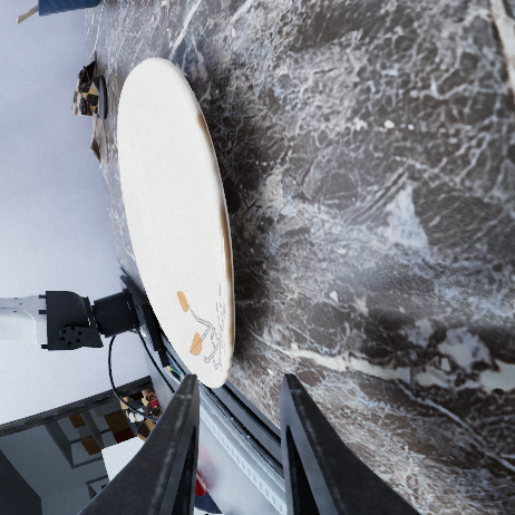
How much more forward travel do the fingers need to be level with pixel (89, 308) in centimetres?
Answer:
Approx. 27.5 cm
The cream plate near (166, 106), left of the hand or right of it?
Answer:
Left
Is pixel (428, 10) on the left or right of the gripper as seen in the photo?
Answer:
Right
L/R offset to pixel (392, 241) from the tips in centimetres?
Answer:
Right by 3.8 cm
For the next grasp on pixel (89, 308), shift left or shift right?
Answer:
Left
